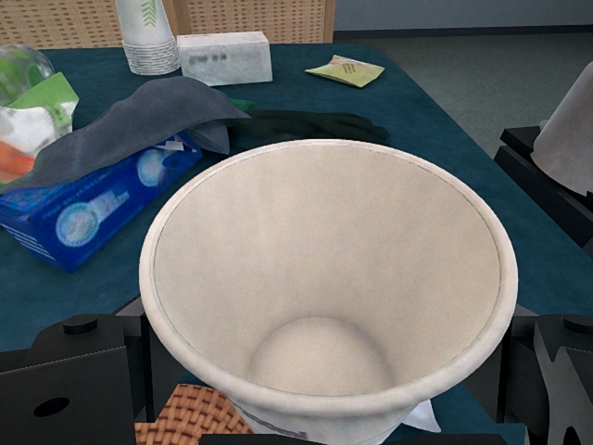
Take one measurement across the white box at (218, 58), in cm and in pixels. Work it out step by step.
Real size ≈ 13.0 cm
Edges: (179, 61), (270, 56)
Size in the image = √((270 - 179)² + (61 - 56)²) = 91 px
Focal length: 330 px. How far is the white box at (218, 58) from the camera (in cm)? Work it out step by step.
Distance from the camera = focal length × real size / size in the image = 330 × 13.0 / 91 = 47.1 cm
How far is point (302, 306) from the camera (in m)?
0.136
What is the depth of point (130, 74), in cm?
53.2
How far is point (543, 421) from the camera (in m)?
0.055
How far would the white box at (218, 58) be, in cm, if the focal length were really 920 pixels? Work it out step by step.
Distance from the camera = focal length × real size / size in the image = 920 × 13.0 / 91 = 131.4 cm
